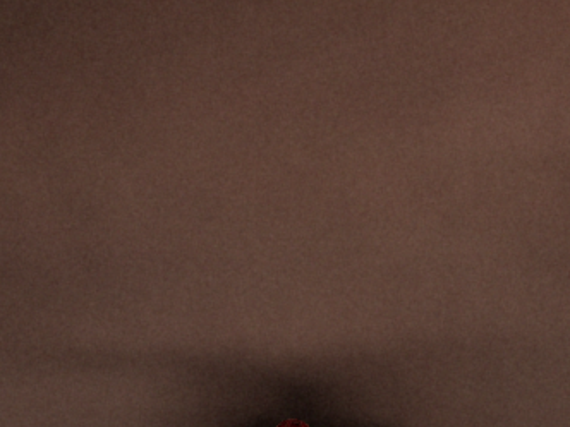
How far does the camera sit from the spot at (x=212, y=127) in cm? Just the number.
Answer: 19.4
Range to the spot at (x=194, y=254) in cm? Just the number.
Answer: 19.3
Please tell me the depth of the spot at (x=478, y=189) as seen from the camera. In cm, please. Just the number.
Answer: 19.1
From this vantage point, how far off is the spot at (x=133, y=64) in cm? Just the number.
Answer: 19.5
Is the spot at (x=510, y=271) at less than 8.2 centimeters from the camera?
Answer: no
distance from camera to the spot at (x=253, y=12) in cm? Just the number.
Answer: 19.5
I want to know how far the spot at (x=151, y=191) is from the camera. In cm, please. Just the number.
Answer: 19.4
